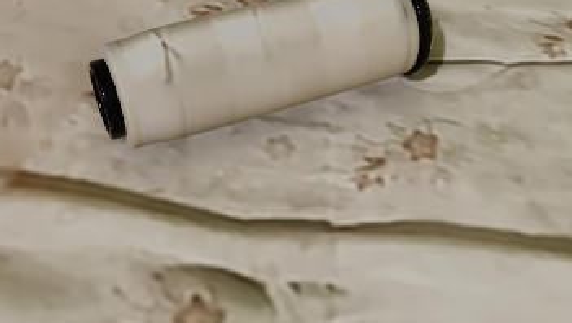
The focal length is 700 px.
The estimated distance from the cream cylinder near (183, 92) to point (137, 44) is 2 cm.
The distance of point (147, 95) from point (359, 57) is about 8 cm.
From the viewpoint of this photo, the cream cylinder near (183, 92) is 23 cm away.
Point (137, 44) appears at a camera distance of 23 cm.
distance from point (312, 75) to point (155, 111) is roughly 6 cm
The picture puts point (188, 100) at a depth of 23 cm.
